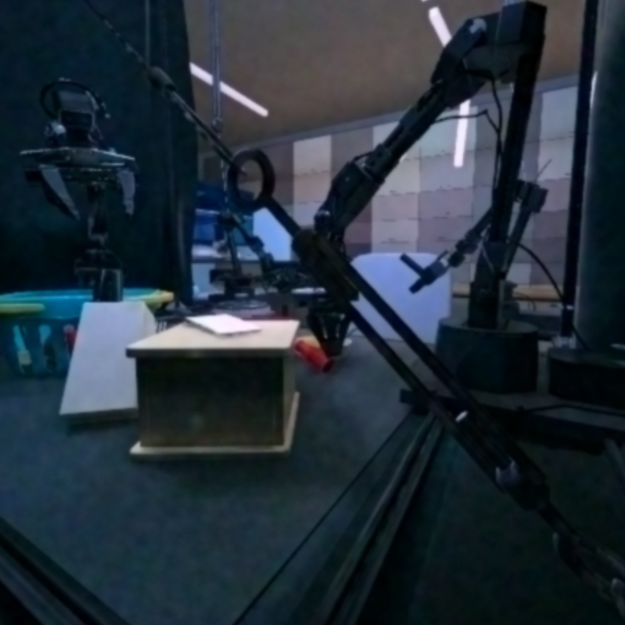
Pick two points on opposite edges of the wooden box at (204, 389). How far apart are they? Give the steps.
Actual size ≈ 15.7 cm
Edge pixels: (137, 390), (294, 388)
Size in the image = √((294 − 137)² + (390 − 388)²) = 157 px
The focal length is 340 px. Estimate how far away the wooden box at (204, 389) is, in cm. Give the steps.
Depth = focal length × actual size / size in the image = 340 × 15.7 / 157 = 34.0 cm
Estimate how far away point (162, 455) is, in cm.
31.5
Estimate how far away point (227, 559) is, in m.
0.214
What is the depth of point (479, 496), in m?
0.275
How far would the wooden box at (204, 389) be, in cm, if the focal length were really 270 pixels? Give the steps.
Depth = focal length × actual size / size in the image = 270 × 15.7 / 157 = 27.0 cm
